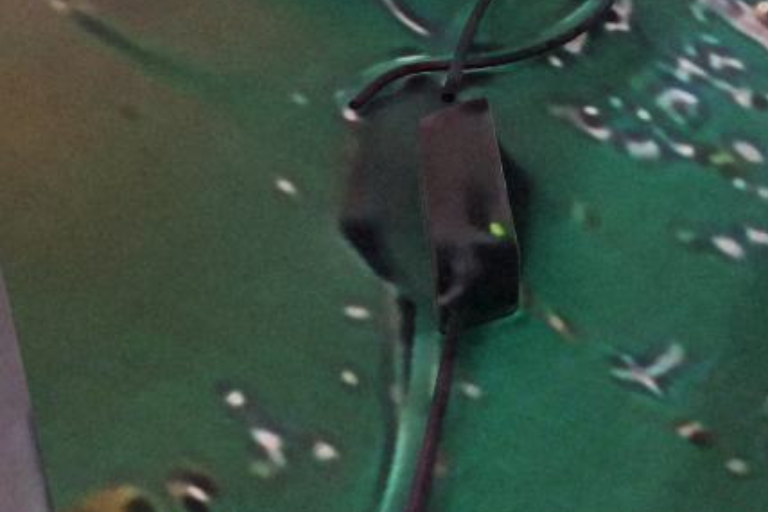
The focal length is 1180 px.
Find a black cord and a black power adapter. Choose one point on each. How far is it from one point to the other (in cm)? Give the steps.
Black cord: pixel (420, 471), depth ~ 42.6 cm
Black power adapter: pixel (471, 232), depth ~ 51.5 cm
Offset across the image ~ 8.0 cm
Depth offset = 51.5 - 42.6 = 8.9 cm
Distance = sqrt(offset across the image**2 + depth offset**2) = sqrt(8.0**2 + 8.9**2) = 12.0 cm
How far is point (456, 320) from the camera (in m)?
0.488
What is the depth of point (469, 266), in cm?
49.4
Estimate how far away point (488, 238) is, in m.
0.512
